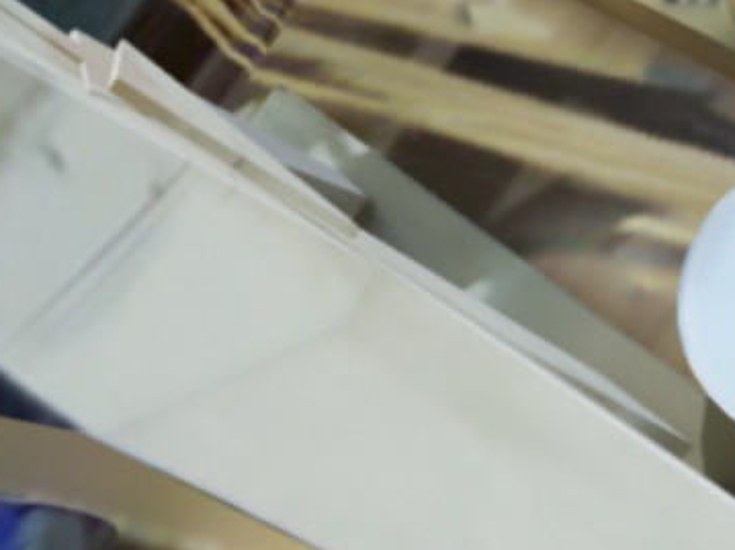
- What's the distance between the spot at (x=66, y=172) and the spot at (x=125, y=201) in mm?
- 12 millimetres
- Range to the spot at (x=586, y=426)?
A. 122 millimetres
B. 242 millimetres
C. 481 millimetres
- B. 242 millimetres
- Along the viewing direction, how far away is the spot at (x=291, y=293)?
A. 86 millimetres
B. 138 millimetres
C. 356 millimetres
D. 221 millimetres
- D. 221 millimetres
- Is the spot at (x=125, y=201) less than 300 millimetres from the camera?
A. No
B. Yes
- B. Yes
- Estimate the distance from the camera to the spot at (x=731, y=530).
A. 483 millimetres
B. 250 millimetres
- B. 250 millimetres
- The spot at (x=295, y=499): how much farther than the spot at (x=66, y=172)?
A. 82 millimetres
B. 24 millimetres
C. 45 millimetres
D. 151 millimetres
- C. 45 millimetres
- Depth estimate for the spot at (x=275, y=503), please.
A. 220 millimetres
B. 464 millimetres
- A. 220 millimetres
